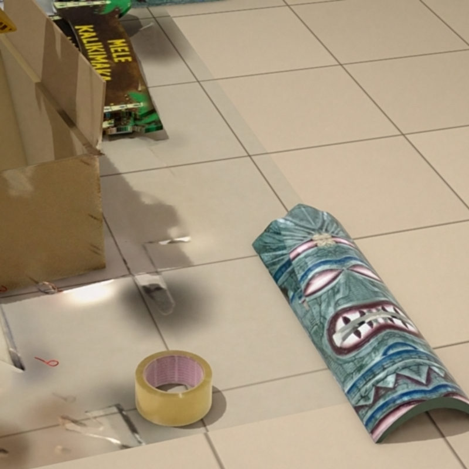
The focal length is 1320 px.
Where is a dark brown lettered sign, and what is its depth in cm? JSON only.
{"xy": [126, 121], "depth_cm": 238.1}
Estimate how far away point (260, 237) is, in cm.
211.2
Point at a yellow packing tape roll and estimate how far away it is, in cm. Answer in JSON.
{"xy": [190, 370], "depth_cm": 181.5}
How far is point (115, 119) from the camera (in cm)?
238.5
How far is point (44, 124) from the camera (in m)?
2.105
